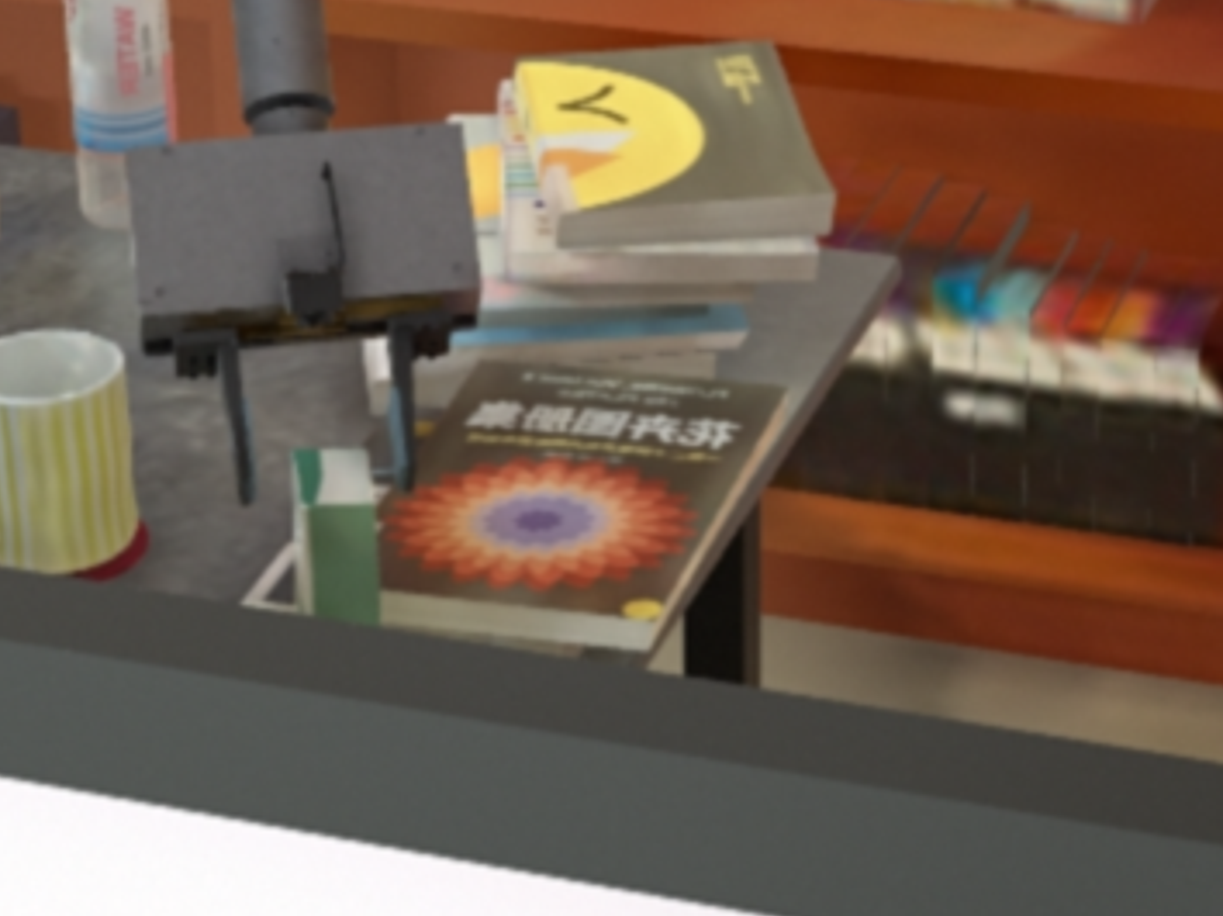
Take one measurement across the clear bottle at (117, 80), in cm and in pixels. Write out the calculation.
Physical span ≈ 5.6 cm
Edges: (72, 84), (172, 76)
Span in the image = √((172 - 72)² + (84 - 76)²) = 100 px
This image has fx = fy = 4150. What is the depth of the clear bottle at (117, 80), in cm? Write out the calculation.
Distance from the camera = focal length · physical span / span in the image = 4150 · 5.6 / 100 = 232.4 cm
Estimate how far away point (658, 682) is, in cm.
104.1
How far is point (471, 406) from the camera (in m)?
2.051
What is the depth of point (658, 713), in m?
1.028
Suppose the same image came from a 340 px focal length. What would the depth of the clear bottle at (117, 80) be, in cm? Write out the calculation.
Distance from the camera = focal length · physical span / span in the image = 340 · 5.6 / 100 = 19.0 cm
